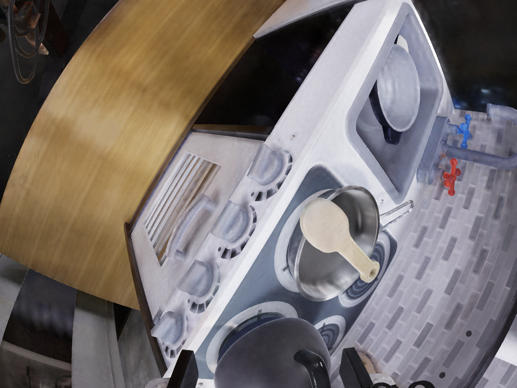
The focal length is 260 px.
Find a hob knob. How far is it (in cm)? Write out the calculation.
Pixel: (267, 168)
Endpoints: (259, 184), (273, 150)
Size in the image = sqrt((273 - 259)^2 + (184 - 150)^2) = 37 px
Physical size ≈ 3.9 cm
Depth = focal length * physical size / size in the image = 260 * 3.9 / 37 = 27.4 cm
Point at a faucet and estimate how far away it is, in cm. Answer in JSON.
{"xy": [486, 160], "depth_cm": 27.3}
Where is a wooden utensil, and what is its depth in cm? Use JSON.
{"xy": [320, 213], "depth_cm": 20.4}
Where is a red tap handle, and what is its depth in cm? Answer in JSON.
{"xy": [453, 175], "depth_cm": 30.8}
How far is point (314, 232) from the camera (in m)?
0.204
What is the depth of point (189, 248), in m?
0.332
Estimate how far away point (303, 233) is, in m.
0.204
